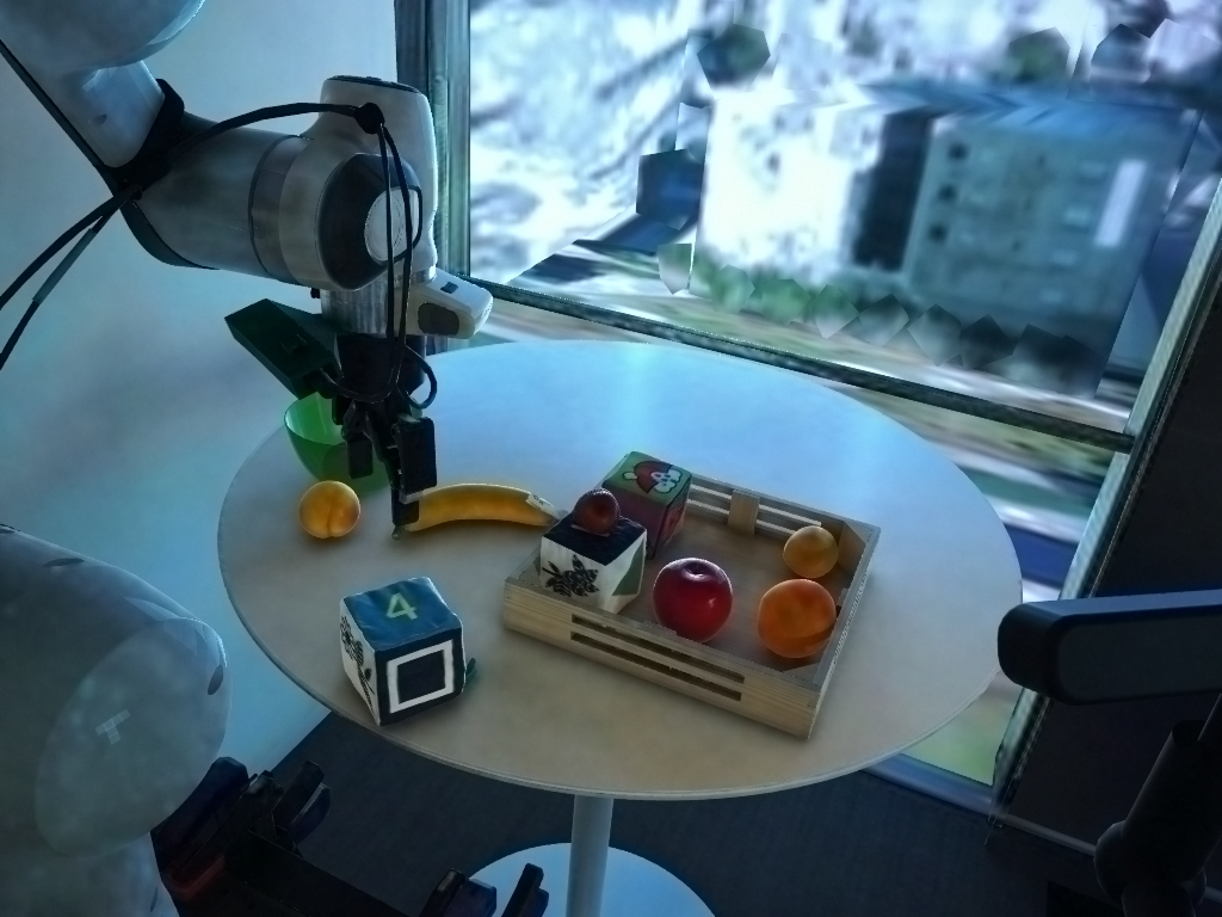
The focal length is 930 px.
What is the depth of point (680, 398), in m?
1.357
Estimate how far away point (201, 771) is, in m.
0.367
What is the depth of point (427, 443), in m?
0.734
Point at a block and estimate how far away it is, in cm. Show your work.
Location: (384, 665)
Edge pixels: (381, 587), (427, 710)
Span in the image = √((427 − 381)² + (710 − 587)²) = 131 px
Real span ≈ 11.0 cm
Distance = focal length × real span ÷ span in the image = 930 × 11.0 ÷ 131 = 78.1 cm
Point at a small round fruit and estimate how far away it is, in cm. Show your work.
Location: (813, 549)
Edge pixels: (793, 570), (830, 533)
Span in the image = √((830 − 793)² + (570 − 533)²) = 52 px
Real span ≈ 5.6 cm
Distance = focal length × real span ÷ span in the image = 930 × 5.6 ÷ 52 = 100.2 cm
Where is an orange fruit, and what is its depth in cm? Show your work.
Location: (812, 620)
Edge pixels: (797, 579), (797, 657)
Span in the image = 657 − 579 = 78 px
Real span ≈ 7.1 cm
Distance = focal length × real span ÷ span in the image = 930 × 7.1 ÷ 78 = 84.7 cm
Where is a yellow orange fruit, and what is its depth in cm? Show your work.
Location: (329, 503)
Edge pixels: (298, 509), (360, 509)
Span in the image = 360 − 298 = 62 px
Real span ≈ 6.2 cm
Distance = focal length × real span ÷ span in the image = 930 × 6.2 ÷ 62 = 93.0 cm
